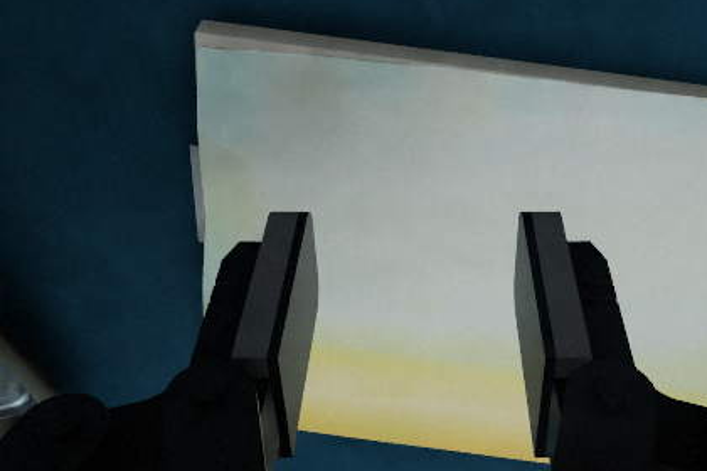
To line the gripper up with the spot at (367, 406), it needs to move 1.9 cm to the left.
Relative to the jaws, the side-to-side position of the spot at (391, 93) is 0.7 cm to the left.
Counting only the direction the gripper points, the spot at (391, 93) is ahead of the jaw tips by 8.6 cm.
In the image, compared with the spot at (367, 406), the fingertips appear higher.
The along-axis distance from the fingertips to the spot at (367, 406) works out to 8.6 cm.
